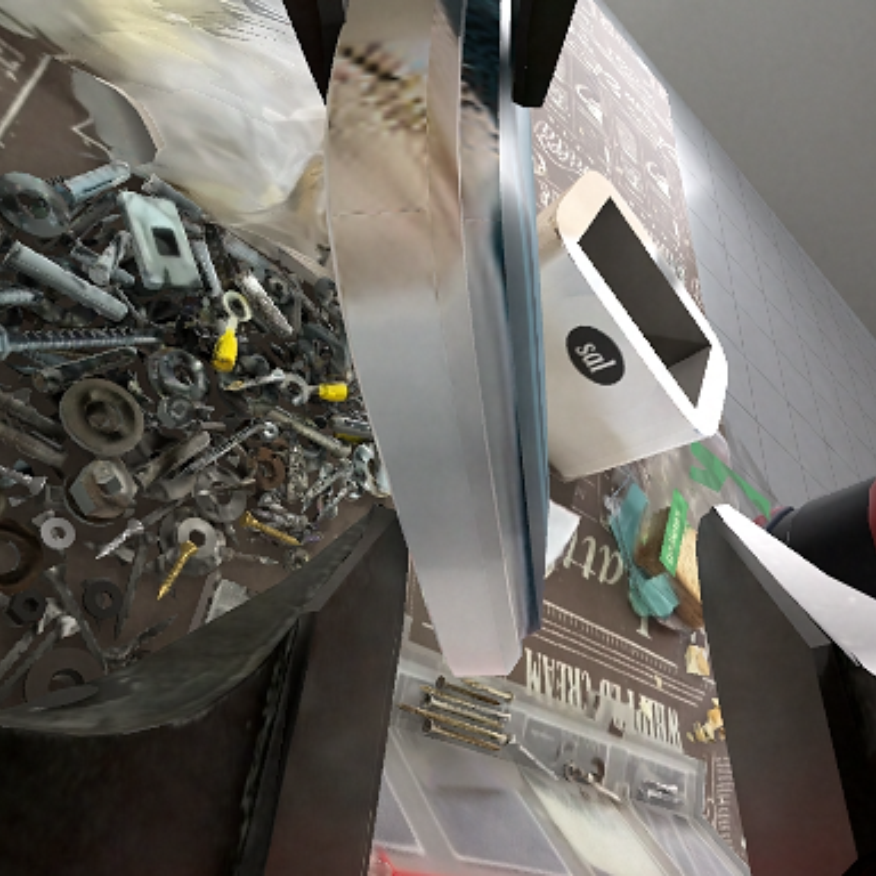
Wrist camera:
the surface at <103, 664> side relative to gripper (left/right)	left
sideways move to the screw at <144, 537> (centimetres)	left by 12.7
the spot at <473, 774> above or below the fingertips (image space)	below
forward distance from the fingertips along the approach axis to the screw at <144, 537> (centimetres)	6.7
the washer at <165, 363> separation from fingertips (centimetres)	20.4
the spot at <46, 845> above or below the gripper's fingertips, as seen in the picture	below
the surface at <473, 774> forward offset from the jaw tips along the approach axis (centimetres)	2.5
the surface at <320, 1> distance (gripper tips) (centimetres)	8.1
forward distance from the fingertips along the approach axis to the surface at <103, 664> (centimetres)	2.4
